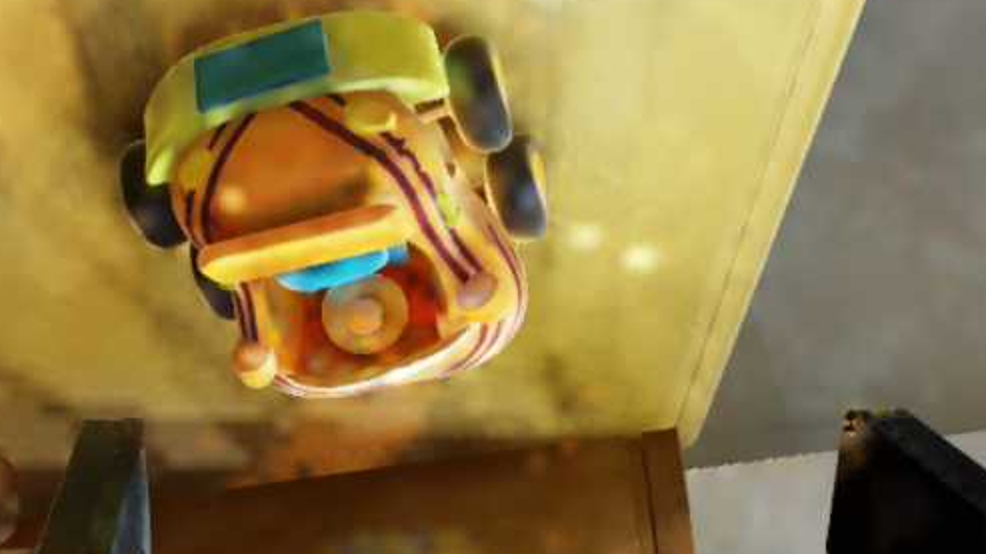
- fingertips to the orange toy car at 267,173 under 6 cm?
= No.
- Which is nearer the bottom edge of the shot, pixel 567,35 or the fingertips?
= The fingertips.
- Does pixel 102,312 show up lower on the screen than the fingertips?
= No.
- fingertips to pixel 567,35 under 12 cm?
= No.
